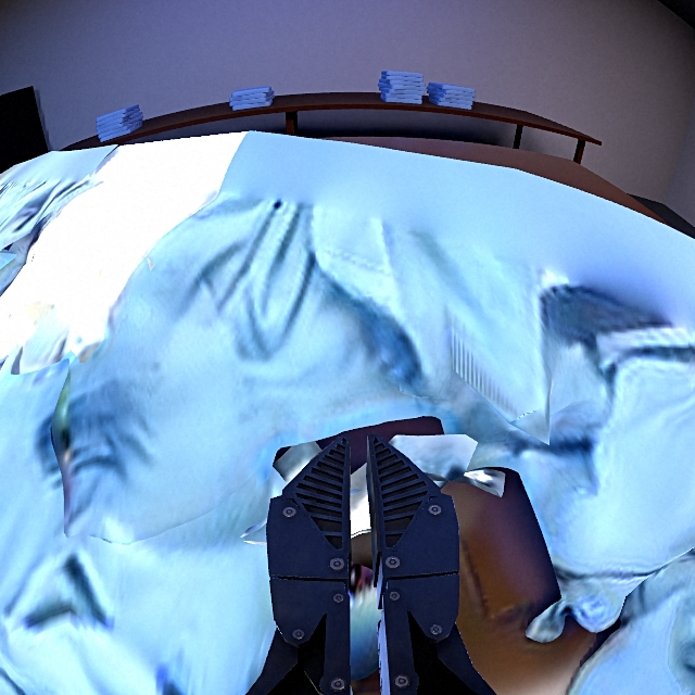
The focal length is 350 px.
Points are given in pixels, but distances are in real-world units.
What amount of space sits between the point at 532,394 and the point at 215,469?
6.44 inches

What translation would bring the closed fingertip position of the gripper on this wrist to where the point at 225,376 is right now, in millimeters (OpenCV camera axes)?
(-79, -35, 43)

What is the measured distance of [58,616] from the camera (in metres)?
0.090

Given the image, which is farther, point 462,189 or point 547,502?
point 462,189

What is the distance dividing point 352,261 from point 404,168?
112 mm

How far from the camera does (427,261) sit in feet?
0.686

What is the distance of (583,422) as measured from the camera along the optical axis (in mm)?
170

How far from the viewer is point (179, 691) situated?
0.078 meters

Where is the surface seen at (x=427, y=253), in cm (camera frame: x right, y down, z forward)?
(5.0, -5.9, 21.1)

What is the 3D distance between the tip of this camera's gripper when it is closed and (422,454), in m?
0.068

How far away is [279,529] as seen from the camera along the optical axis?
10.6 centimetres

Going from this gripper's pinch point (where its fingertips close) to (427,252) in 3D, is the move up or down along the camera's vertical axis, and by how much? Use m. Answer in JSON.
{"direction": "up", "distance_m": 0.112}

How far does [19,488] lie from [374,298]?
8.93 inches

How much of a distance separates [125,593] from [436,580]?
0.139 m

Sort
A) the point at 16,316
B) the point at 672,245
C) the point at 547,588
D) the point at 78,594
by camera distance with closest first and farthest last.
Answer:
the point at 78,594
the point at 672,245
the point at 547,588
the point at 16,316

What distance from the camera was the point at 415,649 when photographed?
6.9 cm

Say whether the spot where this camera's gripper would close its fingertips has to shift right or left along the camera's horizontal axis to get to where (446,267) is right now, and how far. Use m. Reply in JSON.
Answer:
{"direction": "right", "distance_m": 0.054}

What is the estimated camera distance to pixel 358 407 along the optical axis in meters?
0.237

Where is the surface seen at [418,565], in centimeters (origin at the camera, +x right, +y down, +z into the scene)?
(2.2, 6.7, 9.2)

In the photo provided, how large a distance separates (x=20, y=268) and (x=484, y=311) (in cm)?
46.9

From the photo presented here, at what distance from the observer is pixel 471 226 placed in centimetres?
21.0

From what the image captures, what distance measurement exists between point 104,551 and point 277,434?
0.132 meters

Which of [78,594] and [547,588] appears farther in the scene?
[547,588]

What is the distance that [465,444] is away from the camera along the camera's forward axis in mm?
195

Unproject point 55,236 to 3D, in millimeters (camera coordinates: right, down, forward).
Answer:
(-266, -102, 230)

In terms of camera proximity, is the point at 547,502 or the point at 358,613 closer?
the point at 358,613

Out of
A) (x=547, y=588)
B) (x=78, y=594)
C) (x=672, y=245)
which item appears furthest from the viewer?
(x=547, y=588)
